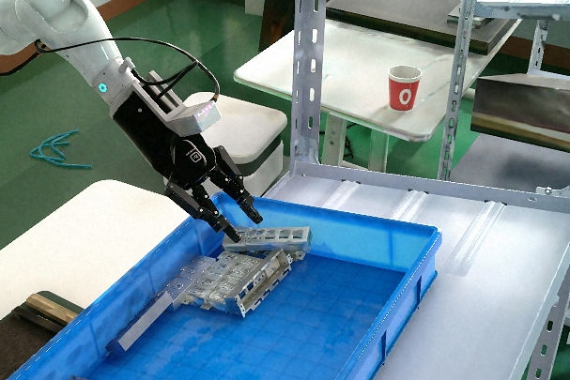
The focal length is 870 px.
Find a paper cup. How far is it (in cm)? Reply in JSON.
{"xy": [409, 81], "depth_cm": 238.7}
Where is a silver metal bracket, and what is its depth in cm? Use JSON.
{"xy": [144, 317], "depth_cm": 111.1}
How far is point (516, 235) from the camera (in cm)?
122.4
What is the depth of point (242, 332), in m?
1.103
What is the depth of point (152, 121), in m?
1.177
